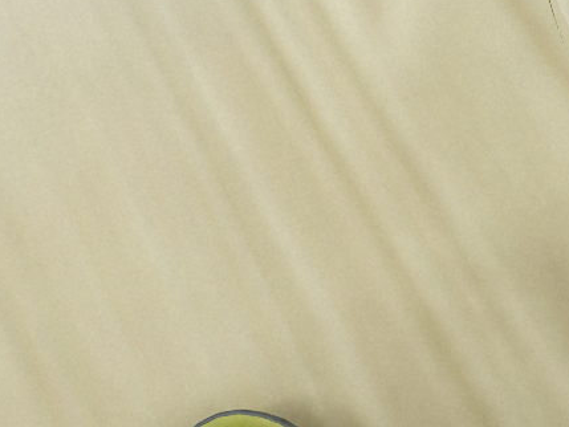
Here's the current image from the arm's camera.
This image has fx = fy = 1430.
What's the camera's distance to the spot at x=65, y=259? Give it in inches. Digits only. 11.5
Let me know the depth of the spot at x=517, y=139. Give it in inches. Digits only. 11.1
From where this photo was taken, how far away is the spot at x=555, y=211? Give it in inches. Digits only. 10.8
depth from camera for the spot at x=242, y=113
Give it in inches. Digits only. 11.7
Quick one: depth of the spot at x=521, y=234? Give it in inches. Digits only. 10.8
